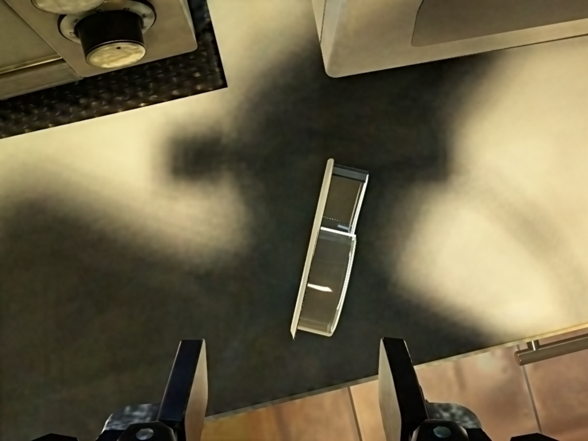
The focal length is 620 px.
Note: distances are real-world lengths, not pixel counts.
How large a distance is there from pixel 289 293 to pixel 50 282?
14.4 centimetres

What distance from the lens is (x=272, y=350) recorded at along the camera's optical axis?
0.369 meters

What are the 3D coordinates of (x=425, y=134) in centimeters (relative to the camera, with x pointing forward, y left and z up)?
(38.3, -8.1, 5.3)

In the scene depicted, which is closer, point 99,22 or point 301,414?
point 99,22

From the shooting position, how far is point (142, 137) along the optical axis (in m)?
0.384

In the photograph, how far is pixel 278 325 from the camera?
1.218 ft

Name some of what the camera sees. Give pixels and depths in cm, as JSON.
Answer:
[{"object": "clear tape pack", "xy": [312, 298], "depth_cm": 31.6}]

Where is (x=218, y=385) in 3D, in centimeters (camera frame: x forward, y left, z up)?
(36.7, 4.4, -9.7)

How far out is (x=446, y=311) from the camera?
1.219 ft

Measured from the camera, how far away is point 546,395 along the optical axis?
127.0cm

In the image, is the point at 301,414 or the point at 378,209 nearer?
the point at 378,209

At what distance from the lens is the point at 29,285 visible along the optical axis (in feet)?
1.229

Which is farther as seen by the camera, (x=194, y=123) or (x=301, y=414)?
(x=301, y=414)

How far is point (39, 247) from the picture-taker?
1.237 feet

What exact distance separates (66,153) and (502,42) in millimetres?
264

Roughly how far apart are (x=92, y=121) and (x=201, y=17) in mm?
94

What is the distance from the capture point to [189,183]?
381mm

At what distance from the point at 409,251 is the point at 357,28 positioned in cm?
14.8
